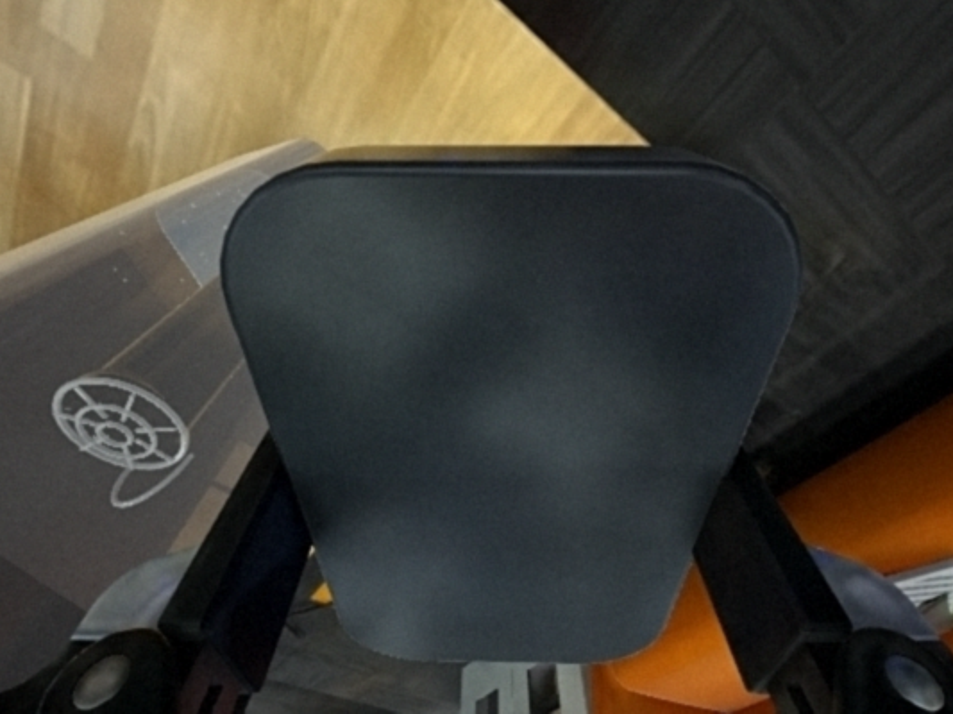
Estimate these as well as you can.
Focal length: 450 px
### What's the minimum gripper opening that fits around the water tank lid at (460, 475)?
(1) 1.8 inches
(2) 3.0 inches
(2) 3.0 inches

